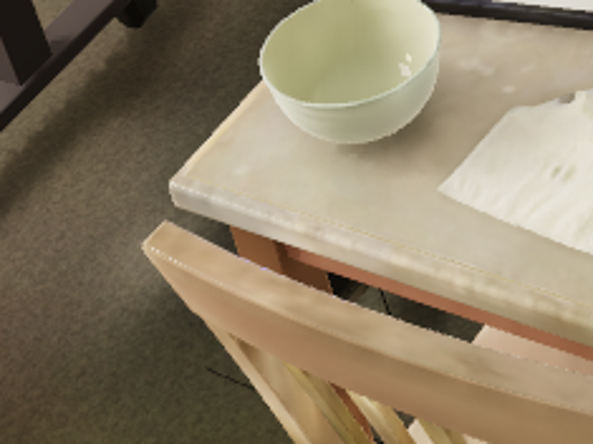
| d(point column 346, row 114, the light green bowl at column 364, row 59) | 0.13 m |
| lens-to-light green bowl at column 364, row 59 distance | 1.63 m |
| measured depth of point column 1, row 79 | 2.87 m |
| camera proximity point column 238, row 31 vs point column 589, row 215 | point column 589, row 215 |
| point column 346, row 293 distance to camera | 2.39 m |
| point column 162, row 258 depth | 1.33 m |
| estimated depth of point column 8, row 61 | 2.82 m |
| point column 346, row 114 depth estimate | 1.51 m |
